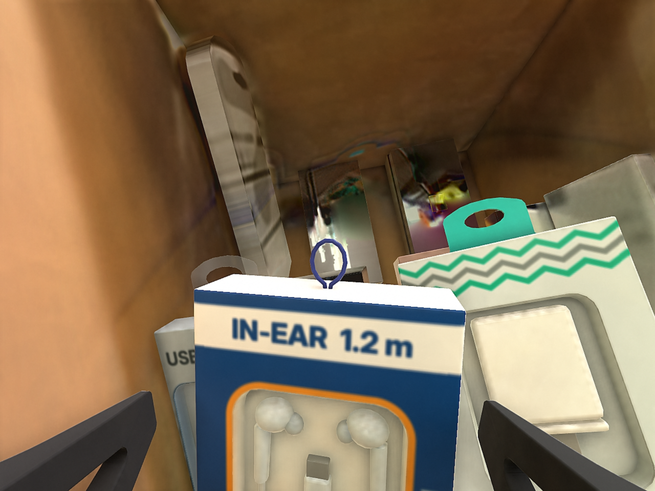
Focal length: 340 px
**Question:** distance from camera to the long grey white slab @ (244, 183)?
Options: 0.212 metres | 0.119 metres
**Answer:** 0.212 metres

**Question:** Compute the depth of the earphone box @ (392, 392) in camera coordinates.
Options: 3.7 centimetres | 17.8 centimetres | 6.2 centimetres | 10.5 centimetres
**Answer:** 10.5 centimetres

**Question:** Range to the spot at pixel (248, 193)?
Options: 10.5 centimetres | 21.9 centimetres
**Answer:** 21.9 centimetres

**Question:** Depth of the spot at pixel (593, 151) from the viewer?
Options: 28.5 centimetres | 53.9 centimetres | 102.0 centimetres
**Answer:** 28.5 centimetres

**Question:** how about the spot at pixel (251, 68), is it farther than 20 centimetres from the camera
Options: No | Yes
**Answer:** Yes

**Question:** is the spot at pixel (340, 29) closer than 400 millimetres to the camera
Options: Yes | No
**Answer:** Yes

